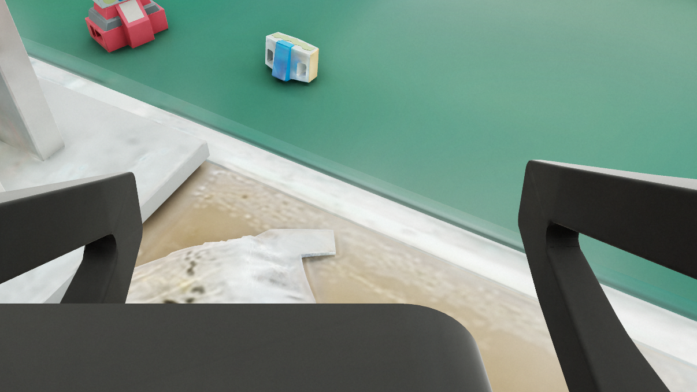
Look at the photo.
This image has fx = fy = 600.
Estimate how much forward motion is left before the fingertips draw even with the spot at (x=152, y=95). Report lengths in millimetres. approx. 263 millimetres
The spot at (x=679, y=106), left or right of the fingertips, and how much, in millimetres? right by 214 millimetres
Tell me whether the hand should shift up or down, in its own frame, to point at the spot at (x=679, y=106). down
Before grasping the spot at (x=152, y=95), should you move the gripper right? no
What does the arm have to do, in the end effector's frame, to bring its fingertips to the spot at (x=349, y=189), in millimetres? right by 11 millimetres, down by 90 millimetres, forward by 173 millimetres
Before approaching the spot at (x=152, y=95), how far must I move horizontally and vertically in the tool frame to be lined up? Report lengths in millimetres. left by 112 millimetres, down by 70 millimetres
